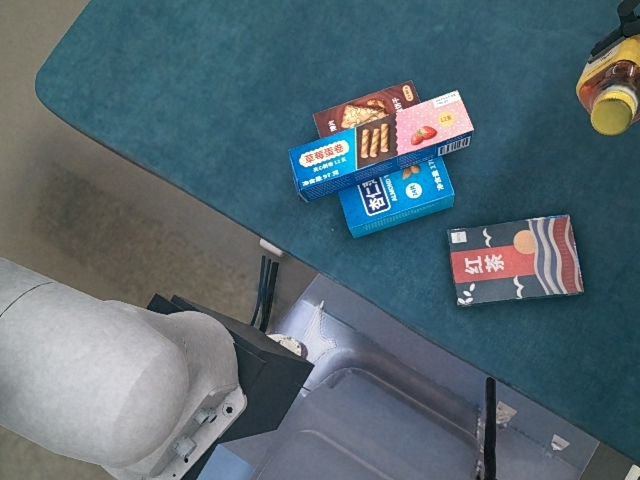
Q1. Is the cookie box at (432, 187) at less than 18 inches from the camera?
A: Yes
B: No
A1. B

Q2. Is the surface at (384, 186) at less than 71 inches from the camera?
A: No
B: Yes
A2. B

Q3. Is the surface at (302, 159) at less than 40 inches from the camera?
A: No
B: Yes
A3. B

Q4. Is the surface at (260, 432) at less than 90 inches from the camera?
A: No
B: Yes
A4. B

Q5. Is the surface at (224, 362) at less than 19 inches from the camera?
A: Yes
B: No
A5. B

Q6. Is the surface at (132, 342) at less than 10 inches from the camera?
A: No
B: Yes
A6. A

